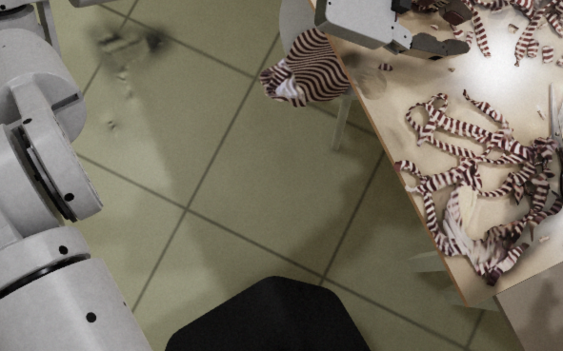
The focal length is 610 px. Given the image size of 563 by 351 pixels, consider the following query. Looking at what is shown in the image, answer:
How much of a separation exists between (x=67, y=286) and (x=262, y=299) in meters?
1.073

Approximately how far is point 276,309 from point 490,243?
2.094ft

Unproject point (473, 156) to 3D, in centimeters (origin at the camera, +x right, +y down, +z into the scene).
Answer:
(33.6, -3.3, 106.2)

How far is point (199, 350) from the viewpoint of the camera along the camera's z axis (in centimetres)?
149.7

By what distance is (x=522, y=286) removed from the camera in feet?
3.395

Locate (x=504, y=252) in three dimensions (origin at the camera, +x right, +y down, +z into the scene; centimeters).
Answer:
(37.8, 13.1, 103.2)

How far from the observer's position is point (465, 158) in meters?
1.062

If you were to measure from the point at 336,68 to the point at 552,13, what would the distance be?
0.429m

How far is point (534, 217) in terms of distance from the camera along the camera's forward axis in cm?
102.6

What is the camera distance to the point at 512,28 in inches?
43.57

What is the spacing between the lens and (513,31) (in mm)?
1107

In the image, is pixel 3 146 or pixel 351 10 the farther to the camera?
pixel 351 10

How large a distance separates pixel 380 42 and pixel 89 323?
668 mm

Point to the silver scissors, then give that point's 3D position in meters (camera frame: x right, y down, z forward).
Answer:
(555,118), at (0.485, -0.101, 1.074)

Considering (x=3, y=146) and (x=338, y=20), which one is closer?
(x=3, y=146)

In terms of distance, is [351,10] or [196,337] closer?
[351,10]

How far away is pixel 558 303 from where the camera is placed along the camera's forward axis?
40.50 inches

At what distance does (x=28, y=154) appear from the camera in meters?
0.498
